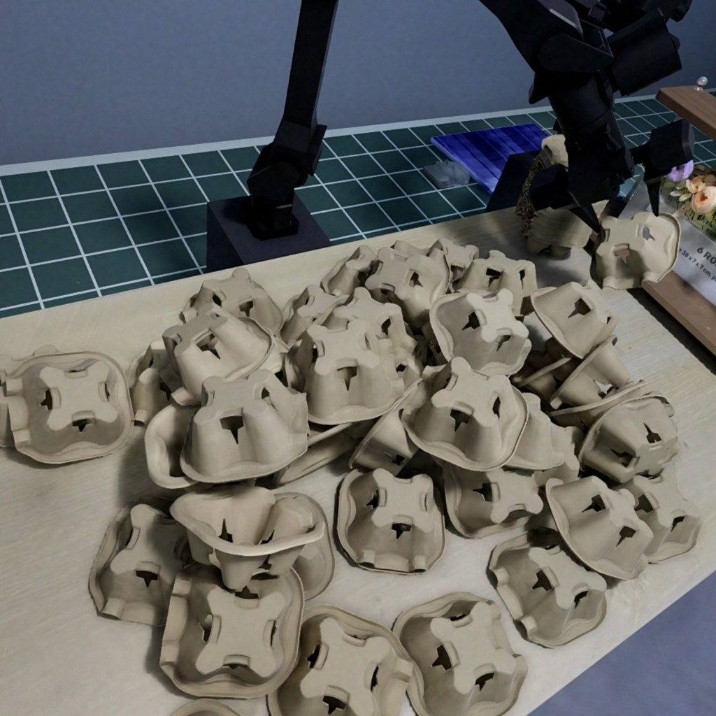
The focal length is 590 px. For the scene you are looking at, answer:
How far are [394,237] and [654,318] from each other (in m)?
0.42

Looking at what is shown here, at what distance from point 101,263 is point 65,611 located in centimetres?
83.6

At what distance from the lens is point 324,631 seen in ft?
1.56

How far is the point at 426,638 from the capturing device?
50.2 cm

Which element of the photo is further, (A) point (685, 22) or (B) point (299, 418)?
(A) point (685, 22)

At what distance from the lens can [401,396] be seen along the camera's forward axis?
0.55m

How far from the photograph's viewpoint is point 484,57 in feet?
5.81

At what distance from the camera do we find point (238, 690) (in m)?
0.47

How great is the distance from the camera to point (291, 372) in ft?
1.87

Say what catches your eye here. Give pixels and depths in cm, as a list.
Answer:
- beige pulp cup carrier (656, 265): 72.3 cm

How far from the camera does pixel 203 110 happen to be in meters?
1.45

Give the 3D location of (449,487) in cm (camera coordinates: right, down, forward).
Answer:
(9.4, 13.4, 60.4)

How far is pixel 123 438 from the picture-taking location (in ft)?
1.96

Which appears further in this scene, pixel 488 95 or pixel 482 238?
pixel 488 95

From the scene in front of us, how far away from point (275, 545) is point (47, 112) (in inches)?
48.81

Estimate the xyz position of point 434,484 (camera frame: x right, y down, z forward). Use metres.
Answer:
(0.081, 0.135, 0.624)

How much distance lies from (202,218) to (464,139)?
0.88 metres

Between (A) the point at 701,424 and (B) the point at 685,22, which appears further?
(B) the point at 685,22
